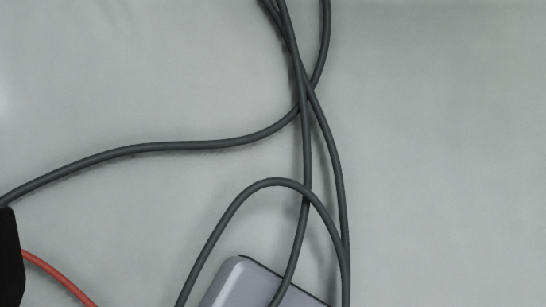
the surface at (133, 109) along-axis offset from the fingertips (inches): 9
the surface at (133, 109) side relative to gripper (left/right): left
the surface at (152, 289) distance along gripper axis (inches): 8
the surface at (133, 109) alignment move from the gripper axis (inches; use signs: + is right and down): (-3, +2)
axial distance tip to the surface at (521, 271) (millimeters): 281
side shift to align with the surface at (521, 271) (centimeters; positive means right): +13
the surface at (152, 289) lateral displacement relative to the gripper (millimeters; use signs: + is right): -78
